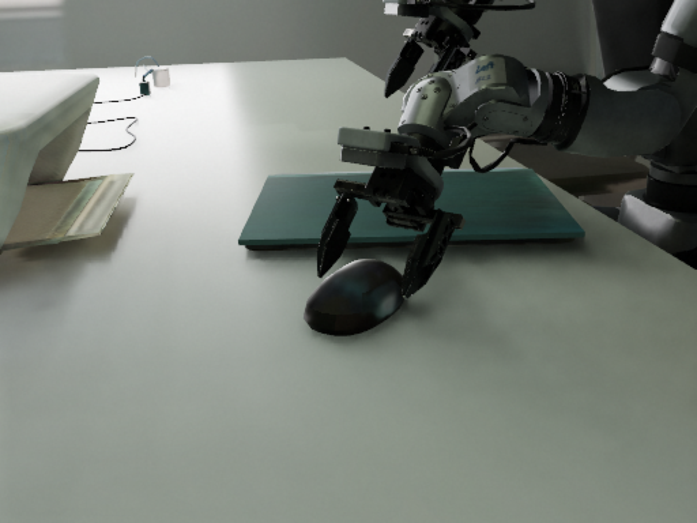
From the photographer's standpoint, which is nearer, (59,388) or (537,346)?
(59,388)

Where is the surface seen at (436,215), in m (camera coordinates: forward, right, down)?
(0.612, 0.072, -0.037)

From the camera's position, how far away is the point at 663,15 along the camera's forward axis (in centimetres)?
72.0

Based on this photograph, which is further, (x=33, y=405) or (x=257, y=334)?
(x=257, y=334)

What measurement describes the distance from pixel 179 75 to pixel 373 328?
1739mm

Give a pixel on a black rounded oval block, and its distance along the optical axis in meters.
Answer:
[376,290], 0.599 meters

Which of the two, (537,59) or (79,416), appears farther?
(537,59)

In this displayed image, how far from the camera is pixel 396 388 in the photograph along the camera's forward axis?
51.0 centimetres

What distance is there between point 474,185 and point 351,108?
0.710 m

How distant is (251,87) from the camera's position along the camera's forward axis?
1876mm

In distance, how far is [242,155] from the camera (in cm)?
117.8

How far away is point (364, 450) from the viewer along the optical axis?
44.6cm

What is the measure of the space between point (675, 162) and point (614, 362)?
362 millimetres

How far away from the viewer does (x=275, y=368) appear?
1.778 ft

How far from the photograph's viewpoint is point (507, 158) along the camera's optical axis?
1.106 metres

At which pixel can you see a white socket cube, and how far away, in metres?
(159, 76), 1.917 metres

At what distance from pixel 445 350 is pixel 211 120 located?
1034 millimetres

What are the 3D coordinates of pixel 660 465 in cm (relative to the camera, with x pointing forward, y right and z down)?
(42.4, 17.6, 11.5)

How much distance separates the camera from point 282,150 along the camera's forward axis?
1205mm
